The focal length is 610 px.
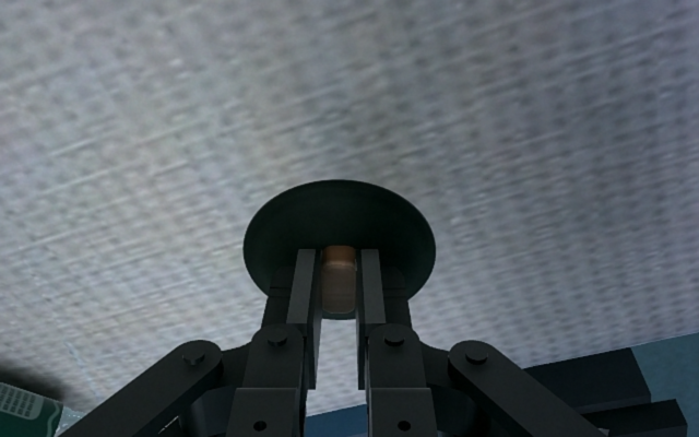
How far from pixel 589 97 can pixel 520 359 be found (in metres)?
0.176

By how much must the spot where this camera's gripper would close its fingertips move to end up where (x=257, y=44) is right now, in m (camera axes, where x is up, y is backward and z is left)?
(0.086, -0.049, 0.032)

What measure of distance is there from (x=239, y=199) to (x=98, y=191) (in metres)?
0.063

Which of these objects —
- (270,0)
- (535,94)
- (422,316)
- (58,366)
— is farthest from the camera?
(58,366)

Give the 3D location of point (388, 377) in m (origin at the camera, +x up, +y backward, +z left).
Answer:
(-0.034, -0.131, -0.008)

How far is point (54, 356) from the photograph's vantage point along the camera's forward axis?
35.4cm

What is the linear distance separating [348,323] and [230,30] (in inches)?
6.93

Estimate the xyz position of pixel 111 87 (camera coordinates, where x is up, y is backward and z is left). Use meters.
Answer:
(0.052, -0.240, 0.094)

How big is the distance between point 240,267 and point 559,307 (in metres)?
0.172

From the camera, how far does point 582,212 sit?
0.937 feet

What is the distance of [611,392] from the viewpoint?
400 millimetres

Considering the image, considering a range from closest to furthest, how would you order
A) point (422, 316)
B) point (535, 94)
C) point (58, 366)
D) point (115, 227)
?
1. point (535, 94)
2. point (115, 227)
3. point (422, 316)
4. point (58, 366)

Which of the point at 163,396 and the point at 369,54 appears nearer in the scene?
the point at 163,396

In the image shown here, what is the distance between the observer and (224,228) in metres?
0.290

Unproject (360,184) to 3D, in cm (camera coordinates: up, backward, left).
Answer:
(1.0, -17.4, -0.3)

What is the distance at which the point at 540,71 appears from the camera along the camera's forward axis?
23.8 centimetres

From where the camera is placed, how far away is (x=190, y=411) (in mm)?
137

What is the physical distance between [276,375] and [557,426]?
58 millimetres

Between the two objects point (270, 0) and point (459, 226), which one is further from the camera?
point (459, 226)

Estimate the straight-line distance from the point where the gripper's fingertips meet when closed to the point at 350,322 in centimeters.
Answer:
16.2

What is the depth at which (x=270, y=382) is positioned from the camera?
0.425 feet

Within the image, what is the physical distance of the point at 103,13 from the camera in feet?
0.723

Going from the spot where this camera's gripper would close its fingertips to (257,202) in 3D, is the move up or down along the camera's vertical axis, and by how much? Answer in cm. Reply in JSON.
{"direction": "up", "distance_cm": 2.8}

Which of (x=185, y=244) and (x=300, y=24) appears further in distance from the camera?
(x=185, y=244)

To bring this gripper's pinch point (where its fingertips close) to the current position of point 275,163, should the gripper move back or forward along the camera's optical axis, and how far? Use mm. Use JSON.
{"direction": "forward", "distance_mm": 85}

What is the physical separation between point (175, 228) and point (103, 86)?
7.7 centimetres

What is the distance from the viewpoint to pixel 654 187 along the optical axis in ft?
0.906
